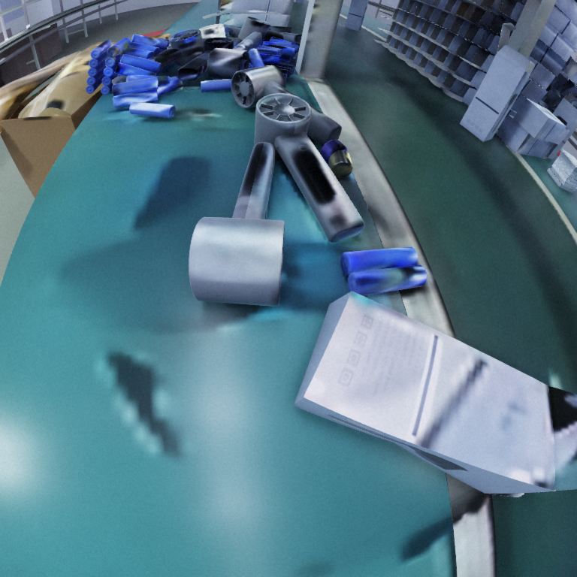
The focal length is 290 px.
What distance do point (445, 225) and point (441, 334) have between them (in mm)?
168

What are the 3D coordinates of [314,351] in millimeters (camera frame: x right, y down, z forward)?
(17, 42, 190)

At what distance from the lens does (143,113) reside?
1.000 ft

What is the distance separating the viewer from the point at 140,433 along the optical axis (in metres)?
0.150

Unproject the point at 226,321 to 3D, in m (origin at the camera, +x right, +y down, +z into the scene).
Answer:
(-0.043, 0.022, 0.196)

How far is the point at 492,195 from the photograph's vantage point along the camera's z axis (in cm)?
34.1

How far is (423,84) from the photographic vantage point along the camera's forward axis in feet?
1.852

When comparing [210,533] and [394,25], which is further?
[394,25]

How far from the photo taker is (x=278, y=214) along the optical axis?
0.819ft

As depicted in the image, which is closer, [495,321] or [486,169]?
[495,321]

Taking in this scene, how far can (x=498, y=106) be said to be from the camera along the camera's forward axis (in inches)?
14.61

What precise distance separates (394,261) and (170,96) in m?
0.396

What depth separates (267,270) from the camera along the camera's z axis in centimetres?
16.0

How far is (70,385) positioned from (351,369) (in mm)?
187

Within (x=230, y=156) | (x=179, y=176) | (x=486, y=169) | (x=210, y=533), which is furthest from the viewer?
(x=486, y=169)

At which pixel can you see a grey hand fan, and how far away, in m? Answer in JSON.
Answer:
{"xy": [277, 117], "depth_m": 0.246}

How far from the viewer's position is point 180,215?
23.6cm

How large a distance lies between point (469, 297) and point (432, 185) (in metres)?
0.157
